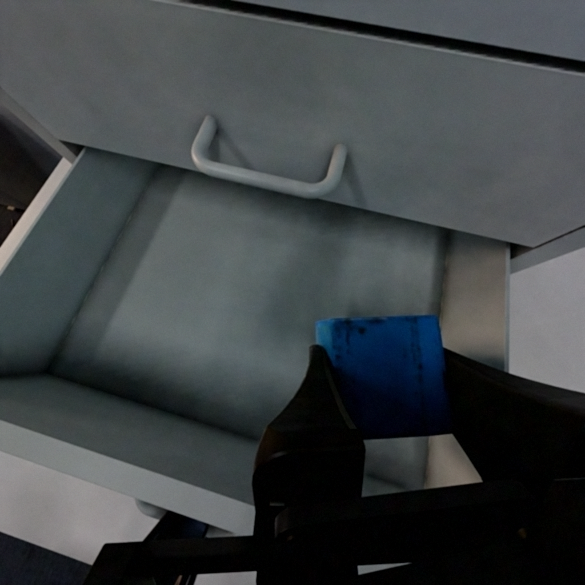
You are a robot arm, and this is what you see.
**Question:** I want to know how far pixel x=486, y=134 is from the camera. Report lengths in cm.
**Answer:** 8.2 cm

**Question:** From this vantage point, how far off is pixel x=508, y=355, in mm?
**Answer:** 124 mm

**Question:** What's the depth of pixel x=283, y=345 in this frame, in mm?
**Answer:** 182 mm

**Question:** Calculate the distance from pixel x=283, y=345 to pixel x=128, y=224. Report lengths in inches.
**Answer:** 7.4 in

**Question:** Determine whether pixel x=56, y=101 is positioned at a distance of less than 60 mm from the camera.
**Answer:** No

